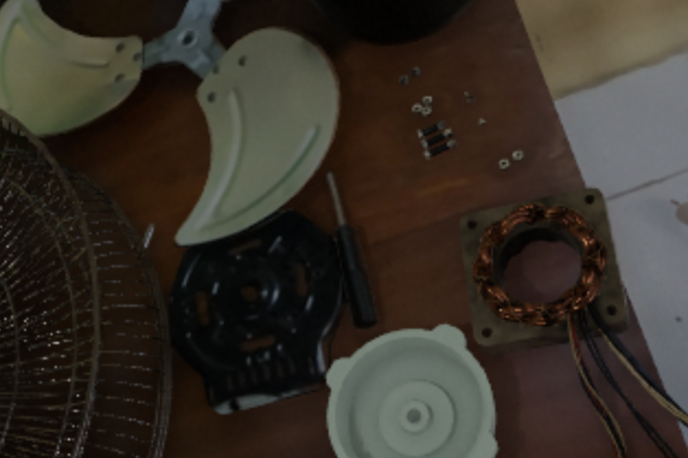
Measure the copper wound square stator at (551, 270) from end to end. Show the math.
Physical size ~ 9.6 cm
Endpoints: (466, 288), (617, 258)
Size in pixels = sqrt((617 - 466)**2 + (288 - 258)**2) = 154 px
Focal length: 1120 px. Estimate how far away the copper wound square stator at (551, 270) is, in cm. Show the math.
Distance from the camera = focal length * physical size / size in pixels = 1120 * 9.6 / 154 = 69.8 cm
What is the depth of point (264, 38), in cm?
91.6
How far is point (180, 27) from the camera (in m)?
0.955
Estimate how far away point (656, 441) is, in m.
0.679
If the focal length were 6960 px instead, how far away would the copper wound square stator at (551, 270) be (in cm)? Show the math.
Distance from the camera = focal length * physical size / size in pixels = 6960 * 9.6 / 154 = 433.9 cm
